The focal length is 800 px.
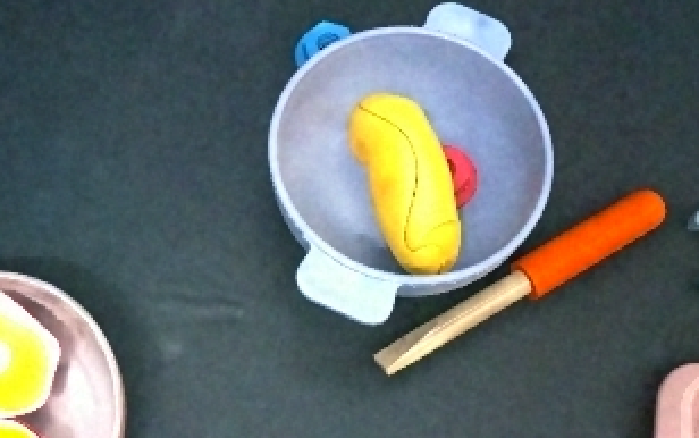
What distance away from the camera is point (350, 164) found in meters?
0.383

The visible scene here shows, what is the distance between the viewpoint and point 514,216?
35.4 centimetres

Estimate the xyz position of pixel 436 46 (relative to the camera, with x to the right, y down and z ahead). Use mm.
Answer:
(40, -78, 360)

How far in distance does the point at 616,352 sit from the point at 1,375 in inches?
10.26

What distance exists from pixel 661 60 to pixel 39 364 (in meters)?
0.338

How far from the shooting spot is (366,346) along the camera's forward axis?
0.355 m

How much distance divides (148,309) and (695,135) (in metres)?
0.282

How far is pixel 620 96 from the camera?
0.413 metres

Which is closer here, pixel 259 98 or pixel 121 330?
pixel 121 330

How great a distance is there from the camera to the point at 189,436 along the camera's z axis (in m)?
0.336

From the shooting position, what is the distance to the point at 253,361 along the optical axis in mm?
349

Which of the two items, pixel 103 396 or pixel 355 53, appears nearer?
pixel 103 396

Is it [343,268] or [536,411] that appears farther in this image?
[536,411]

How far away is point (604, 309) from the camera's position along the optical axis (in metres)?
0.368

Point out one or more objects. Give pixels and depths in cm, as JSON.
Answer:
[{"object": "toy banana", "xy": [402, 169], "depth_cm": 33.3}]

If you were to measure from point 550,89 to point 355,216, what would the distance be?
127mm

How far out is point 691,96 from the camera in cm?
41.6

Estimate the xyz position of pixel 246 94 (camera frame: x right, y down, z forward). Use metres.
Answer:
(-0.052, -0.063, 0.400)
